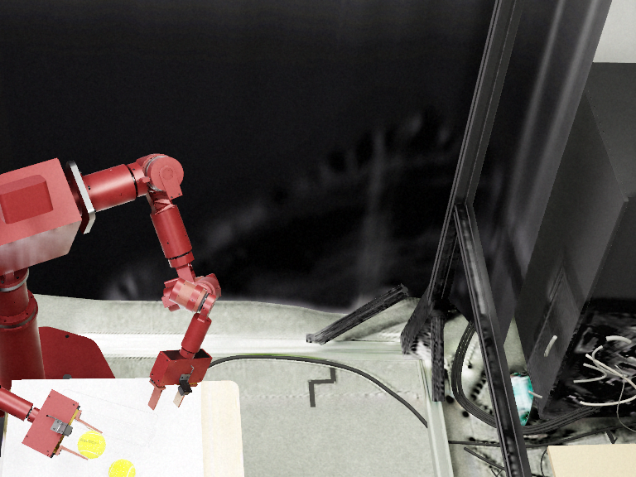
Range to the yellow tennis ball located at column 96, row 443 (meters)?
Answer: 2.76 m
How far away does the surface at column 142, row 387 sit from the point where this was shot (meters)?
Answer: 3.09 m
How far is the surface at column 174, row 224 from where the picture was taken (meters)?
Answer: 3.02 m
